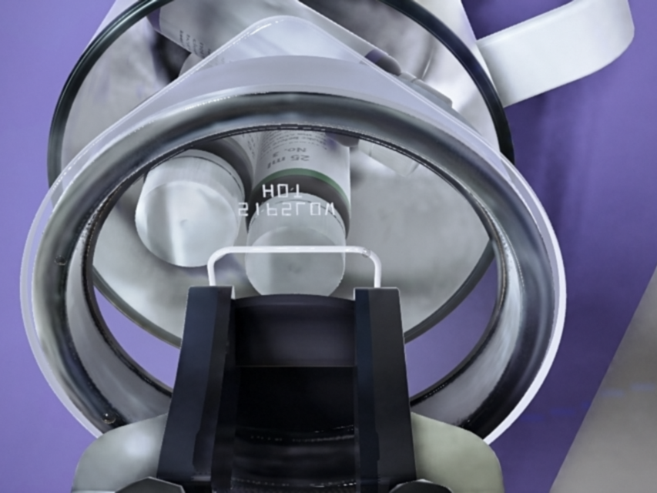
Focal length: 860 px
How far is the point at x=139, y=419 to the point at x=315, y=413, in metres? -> About 0.032 m.
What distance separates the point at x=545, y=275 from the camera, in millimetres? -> Maybe 131 mm.
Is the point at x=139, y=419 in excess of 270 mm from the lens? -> no
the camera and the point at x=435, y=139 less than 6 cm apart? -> no
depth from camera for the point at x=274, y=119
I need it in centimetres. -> The depth is 11.6 cm.
